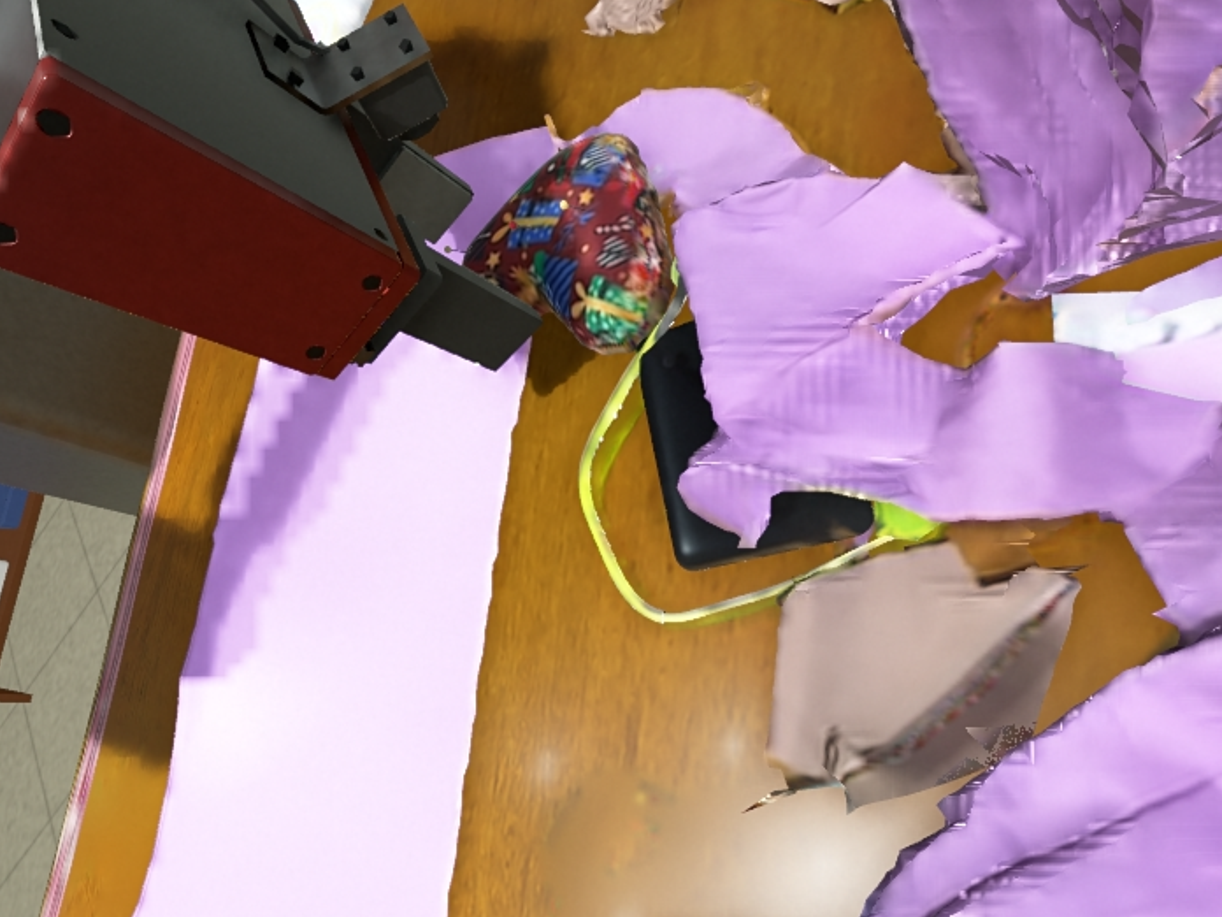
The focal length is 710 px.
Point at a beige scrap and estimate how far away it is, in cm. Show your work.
Position in the image: (945, 685)
Opposite edges: (872, 557), (947, 783)
Apparent size = √((947 − 872)² + (783 − 557)²) = 238 px
Physical size ≈ 6.6 cm
Distance = focal length × physical size / apparent size = 710 × 6.6 / 238 = 19.7 cm
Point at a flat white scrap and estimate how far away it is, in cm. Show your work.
Position in the image: (1219, 343)
Opposite edges: (1196, 302), (1197, 400)
Apparent size = √((1197 − 1196)² + (400 − 302)²) = 98 px
Physical size ≈ 2.7 cm
Distance = focal length × physical size / apparent size = 710 × 2.7 / 98 = 19.6 cm
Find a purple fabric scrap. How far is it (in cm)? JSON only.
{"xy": [754, 227], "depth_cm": 23.9}
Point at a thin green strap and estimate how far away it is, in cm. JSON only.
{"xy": [766, 592], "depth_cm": 22.6}
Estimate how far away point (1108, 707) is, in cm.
15.3
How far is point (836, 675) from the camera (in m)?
0.21
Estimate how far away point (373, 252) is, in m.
0.18
